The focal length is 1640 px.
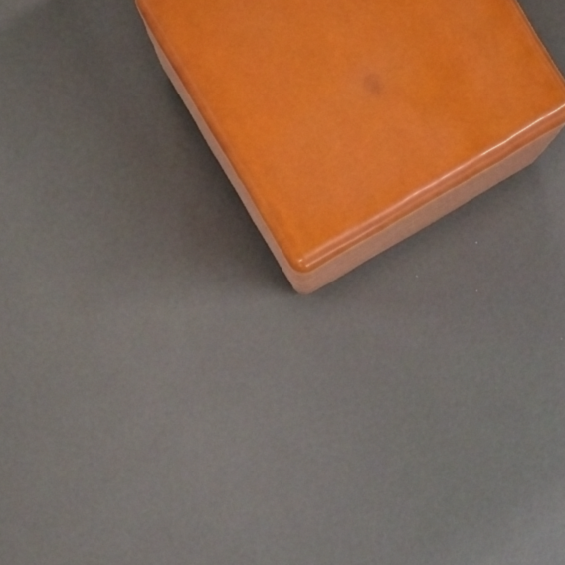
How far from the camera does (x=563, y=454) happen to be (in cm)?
28.5

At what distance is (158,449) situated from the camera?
0.286m

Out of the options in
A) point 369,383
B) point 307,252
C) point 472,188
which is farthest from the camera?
point 369,383

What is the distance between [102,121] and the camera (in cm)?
29.1

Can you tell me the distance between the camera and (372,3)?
0.790 ft

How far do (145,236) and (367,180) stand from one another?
0.062 metres

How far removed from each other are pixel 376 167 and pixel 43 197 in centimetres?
7.6

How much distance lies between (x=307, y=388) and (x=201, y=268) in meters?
0.028

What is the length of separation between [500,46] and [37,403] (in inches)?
4.11

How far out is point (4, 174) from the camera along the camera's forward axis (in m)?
0.291

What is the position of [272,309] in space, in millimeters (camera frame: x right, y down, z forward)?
(-2, 5, 288)

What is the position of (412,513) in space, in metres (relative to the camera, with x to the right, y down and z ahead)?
(0.022, 0.040, 0.285)

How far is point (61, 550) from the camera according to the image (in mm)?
285

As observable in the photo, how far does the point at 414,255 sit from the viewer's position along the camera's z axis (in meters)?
0.288

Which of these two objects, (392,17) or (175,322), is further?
(175,322)

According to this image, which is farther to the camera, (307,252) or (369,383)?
(369,383)

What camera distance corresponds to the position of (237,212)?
28.9 cm
